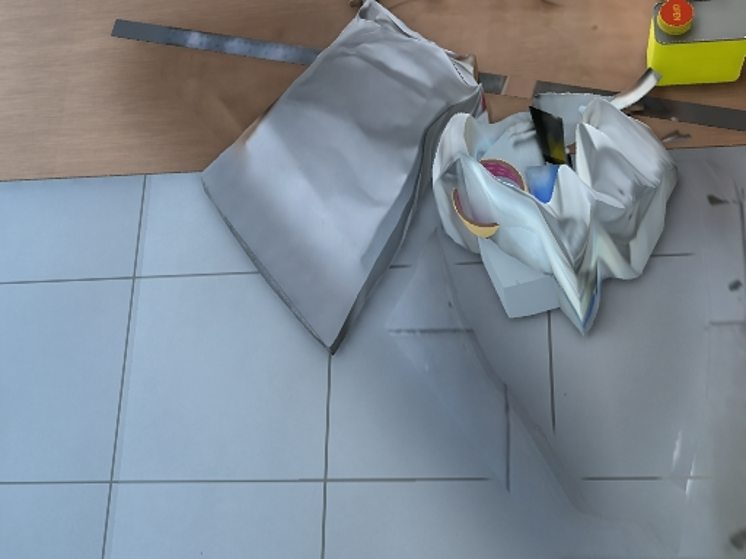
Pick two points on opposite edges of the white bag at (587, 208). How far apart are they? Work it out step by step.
Actual size ≈ 27.3 cm
Opposite edges: (454, 240), (673, 188)
Size in pixels = √((673 - 454)² + (240 - 188)²) = 225 px
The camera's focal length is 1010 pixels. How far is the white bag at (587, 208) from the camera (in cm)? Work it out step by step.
Distance from the camera = focal length · actual size / size in pixels = 1010 · 27.3 / 225 = 122.5 cm
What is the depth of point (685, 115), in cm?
128.2
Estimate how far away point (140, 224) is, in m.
1.365
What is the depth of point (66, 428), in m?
1.278
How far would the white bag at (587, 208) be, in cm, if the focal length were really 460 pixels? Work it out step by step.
Distance from the camera = focal length · actual size / size in pixels = 460 · 27.3 / 225 = 55.8 cm
